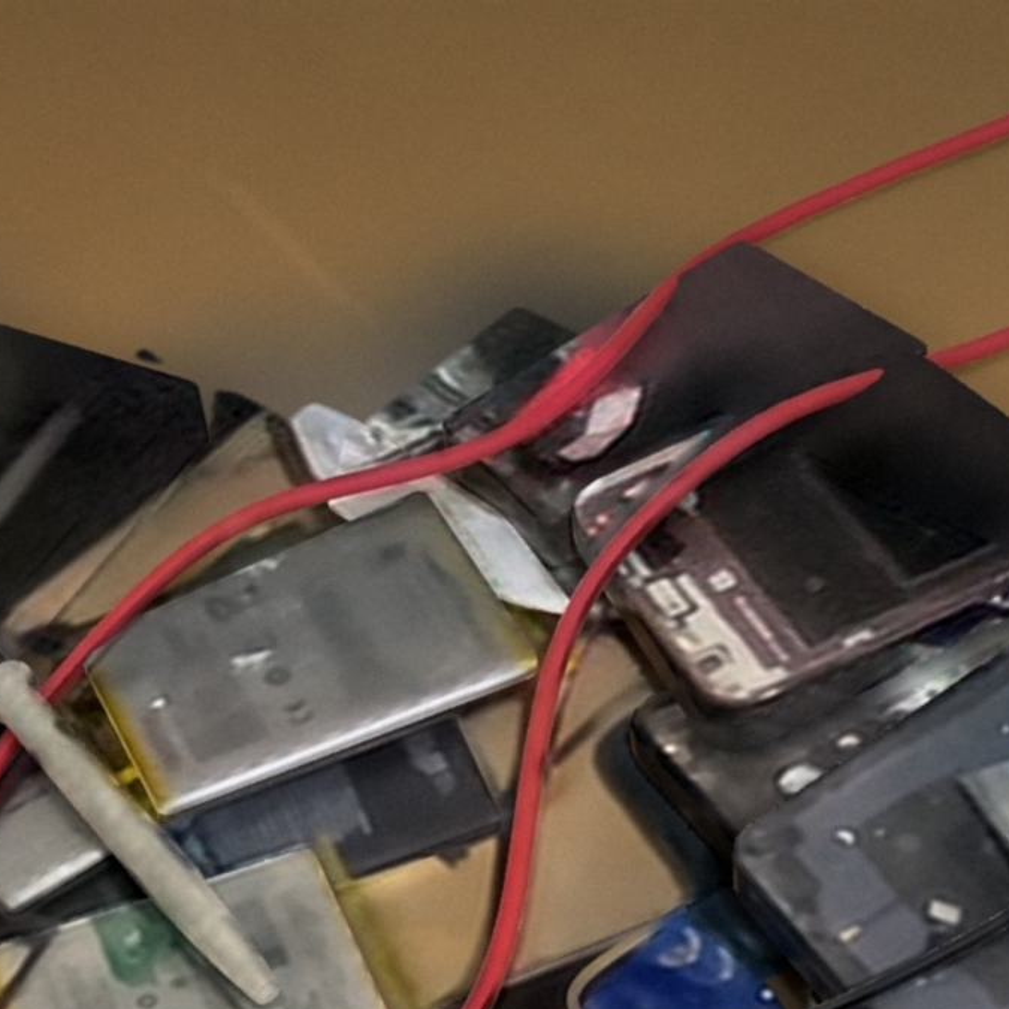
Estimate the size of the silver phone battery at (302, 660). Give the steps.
True span ≈ 9.0 cm
Edges: (122, 742), (485, 578)
Span in pixels = sqrt((485 - 122)^2 + (742 - 578)^2) = 398 px
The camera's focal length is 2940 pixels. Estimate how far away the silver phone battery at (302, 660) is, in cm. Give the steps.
Distance from the camera = focal length * true span / span in pixels = 2940 * 9.0 / 398 = 66.5 cm
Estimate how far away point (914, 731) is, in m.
0.585
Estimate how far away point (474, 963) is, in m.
0.605
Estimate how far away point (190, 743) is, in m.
0.619
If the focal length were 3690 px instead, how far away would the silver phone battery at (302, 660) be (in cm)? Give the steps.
Distance from the camera = focal length * true span / span in pixels = 3690 * 9.0 / 398 = 83.4 cm
